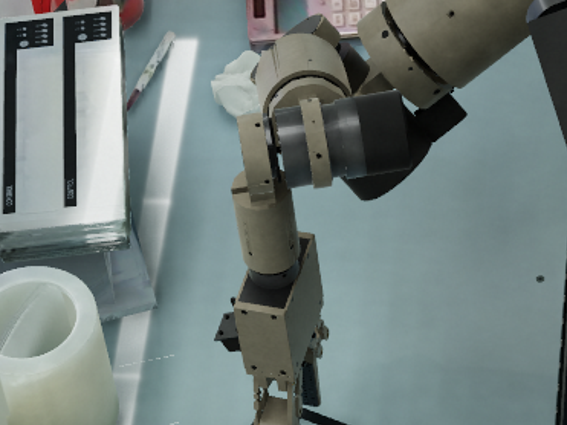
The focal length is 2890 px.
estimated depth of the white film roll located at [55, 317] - 2.35 metres
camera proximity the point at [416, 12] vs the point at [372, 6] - the point at [416, 12]
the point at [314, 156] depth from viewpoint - 2.03 metres
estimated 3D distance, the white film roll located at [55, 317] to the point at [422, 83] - 0.36 metres
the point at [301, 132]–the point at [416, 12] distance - 0.24 metres
